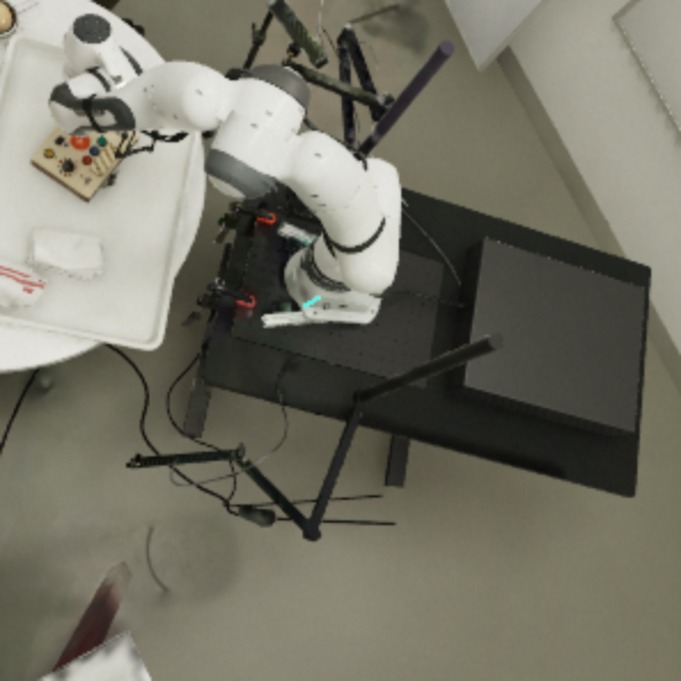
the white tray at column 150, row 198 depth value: 1.85 m
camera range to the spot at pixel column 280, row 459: 2.58 m
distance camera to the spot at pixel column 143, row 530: 2.41 m
